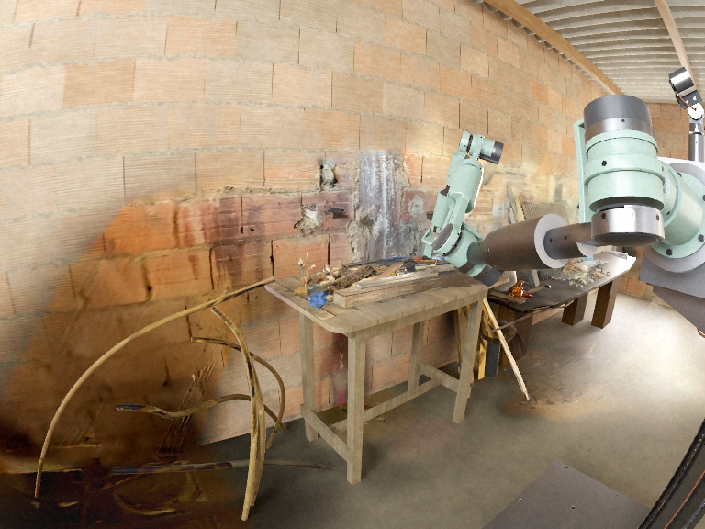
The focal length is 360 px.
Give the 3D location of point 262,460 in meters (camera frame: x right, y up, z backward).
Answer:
(-0.345, -0.756, -1.208)

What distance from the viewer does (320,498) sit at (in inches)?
52.08

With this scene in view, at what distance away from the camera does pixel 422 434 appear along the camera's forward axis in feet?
5.738

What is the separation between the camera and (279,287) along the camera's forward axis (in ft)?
4.739

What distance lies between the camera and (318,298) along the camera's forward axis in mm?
1274

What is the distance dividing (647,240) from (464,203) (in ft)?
1.417

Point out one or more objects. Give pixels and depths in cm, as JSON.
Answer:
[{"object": "weathered board", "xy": [380, 293], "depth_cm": 130.3}, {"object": "weathered wooden strip", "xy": [418, 275], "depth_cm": 142.5}]

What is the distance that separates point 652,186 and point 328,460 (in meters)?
1.714

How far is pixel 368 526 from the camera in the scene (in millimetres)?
1172

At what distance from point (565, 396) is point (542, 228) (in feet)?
7.034

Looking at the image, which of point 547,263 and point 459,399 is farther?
point 459,399

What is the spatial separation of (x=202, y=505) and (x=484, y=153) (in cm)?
167.2

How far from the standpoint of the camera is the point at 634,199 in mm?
271

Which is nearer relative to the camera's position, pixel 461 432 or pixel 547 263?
pixel 547 263

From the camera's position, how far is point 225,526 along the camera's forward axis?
111.5 cm

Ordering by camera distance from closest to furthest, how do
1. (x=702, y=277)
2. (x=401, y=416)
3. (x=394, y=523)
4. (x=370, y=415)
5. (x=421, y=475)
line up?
1. (x=702, y=277)
2. (x=394, y=523)
3. (x=421, y=475)
4. (x=370, y=415)
5. (x=401, y=416)

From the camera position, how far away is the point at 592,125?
0.987ft

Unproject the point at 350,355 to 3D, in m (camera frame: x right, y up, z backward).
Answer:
(-0.008, -0.329, -1.261)
